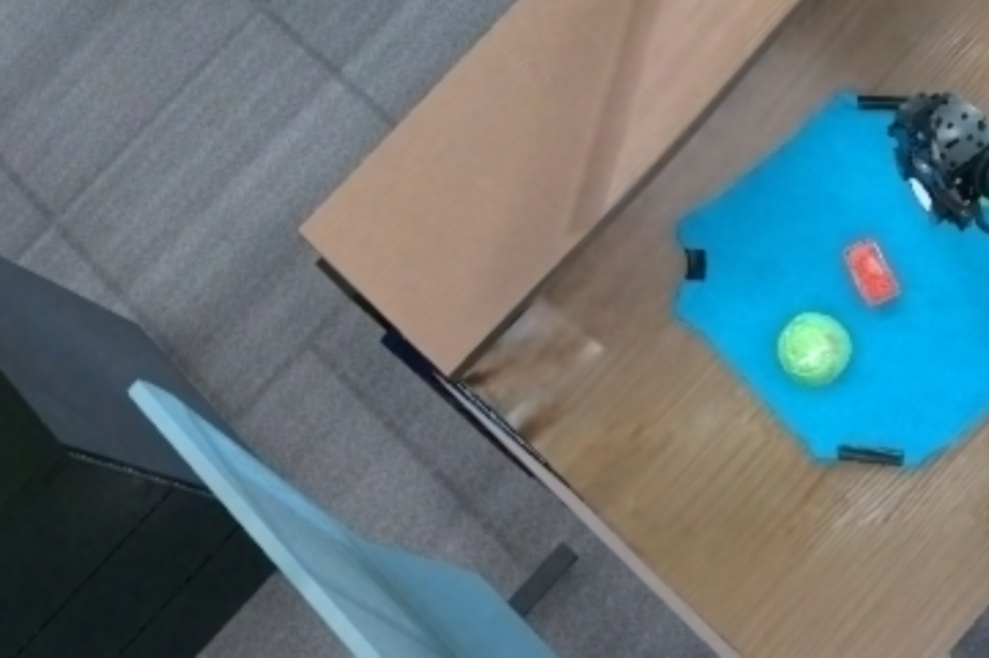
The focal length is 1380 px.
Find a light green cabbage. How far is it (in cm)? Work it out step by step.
Location: (815, 352)
Opposite edges: (789, 374), (839, 323)
Size in the image = sqrt((839 - 789)^2 + (374 - 323)^2) = 71 px
Actual size: about 6.2 cm
Distance = focal length * actual size / size in the image = 1380 * 6.2 / 71 = 120.5 cm
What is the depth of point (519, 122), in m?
1.220
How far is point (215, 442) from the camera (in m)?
1.301
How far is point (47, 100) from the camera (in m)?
2.404
